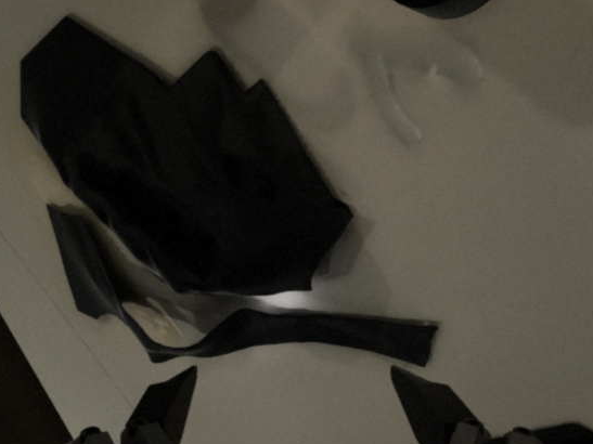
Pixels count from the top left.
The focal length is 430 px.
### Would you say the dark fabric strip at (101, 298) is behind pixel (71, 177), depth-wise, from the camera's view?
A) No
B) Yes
B

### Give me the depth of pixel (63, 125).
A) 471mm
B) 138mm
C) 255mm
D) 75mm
A

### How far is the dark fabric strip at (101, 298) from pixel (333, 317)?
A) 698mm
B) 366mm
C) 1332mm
B

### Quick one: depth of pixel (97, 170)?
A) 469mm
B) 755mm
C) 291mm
A

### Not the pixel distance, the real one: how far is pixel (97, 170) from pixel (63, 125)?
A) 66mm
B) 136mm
A

